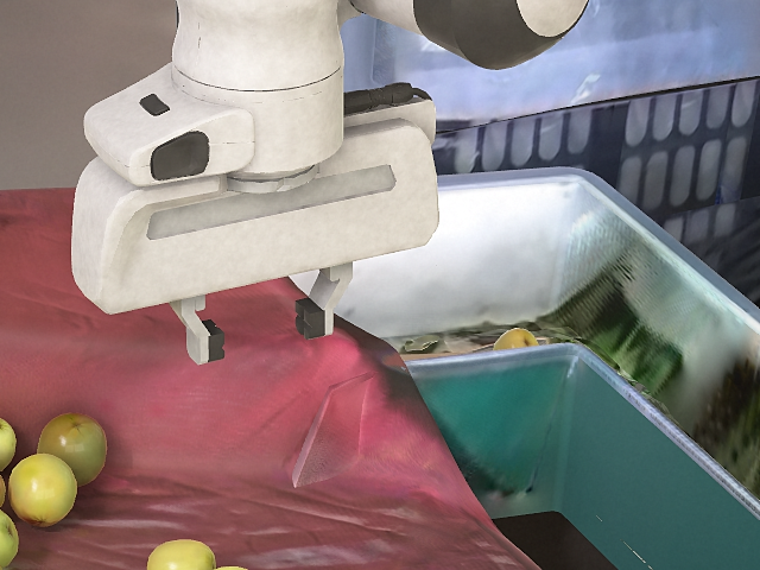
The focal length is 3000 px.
<question>Does the plum at pixel x=40, y=493 measure less than 0.087 m from side to side? (yes/no)</question>
<answer>Yes.</answer>
<question>How far is the plum at pixel x=40, y=493 from where the picture was taken, in meters?</question>
<answer>1.6 m or so.</answer>
